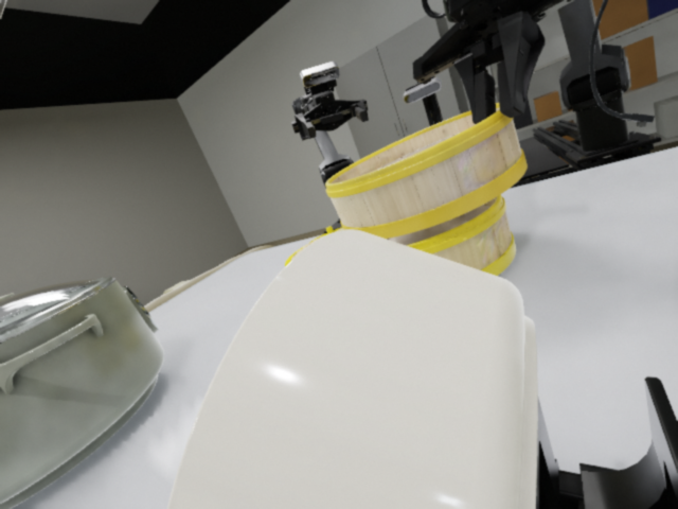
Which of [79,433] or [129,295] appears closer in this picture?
[79,433]

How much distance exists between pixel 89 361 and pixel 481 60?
0.453m

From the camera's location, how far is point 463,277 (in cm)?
6.8

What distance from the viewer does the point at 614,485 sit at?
0.374 ft

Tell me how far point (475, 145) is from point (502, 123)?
3.8cm

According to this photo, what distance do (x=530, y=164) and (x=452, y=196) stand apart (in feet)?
2.480

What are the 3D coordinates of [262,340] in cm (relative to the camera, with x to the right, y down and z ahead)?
(-1.3, 1.4, 5.4)

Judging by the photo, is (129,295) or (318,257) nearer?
(318,257)

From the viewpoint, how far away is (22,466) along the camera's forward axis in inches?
10.14

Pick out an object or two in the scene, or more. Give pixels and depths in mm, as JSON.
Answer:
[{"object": "bamboo steamer basket", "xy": [423, 199], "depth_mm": 289}, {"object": "cookware", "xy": [18, 309], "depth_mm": 290}]

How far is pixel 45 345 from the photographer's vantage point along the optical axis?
0.822 feet

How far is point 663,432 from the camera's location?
0.267ft

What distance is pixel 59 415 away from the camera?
10.79 inches

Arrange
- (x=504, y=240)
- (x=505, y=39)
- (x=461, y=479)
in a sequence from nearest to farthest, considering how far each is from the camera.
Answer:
1. (x=461, y=479)
2. (x=505, y=39)
3. (x=504, y=240)

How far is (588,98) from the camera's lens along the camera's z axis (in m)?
0.614

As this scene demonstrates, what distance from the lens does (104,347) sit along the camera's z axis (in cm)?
31.4

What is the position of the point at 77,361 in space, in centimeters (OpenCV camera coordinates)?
(-23.4, 9.5, 29.1)

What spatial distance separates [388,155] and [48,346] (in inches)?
16.80
